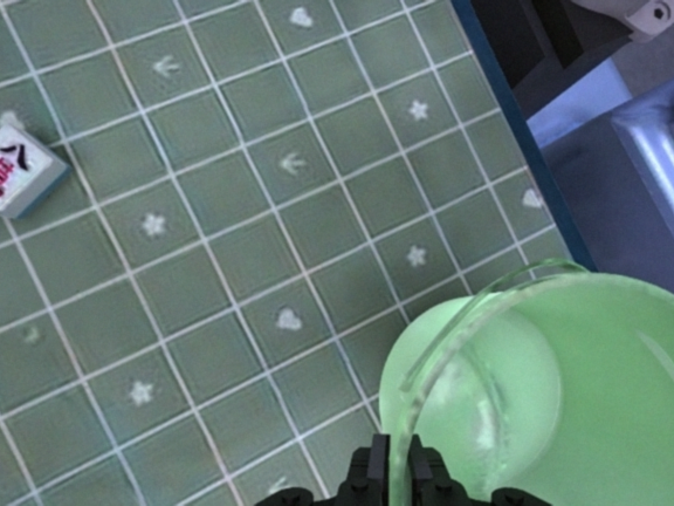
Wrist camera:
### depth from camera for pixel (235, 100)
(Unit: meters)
Its depth is about 0.27 meters.

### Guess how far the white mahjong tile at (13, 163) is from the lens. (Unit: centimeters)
The depth is 24 centimeters.

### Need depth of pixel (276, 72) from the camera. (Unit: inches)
I'd say 11 inches.

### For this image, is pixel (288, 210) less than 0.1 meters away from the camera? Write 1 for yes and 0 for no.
0

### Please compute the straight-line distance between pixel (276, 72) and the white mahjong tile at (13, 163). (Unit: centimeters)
Straight line: 16 centimeters.

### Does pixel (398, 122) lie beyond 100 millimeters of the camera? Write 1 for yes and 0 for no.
1

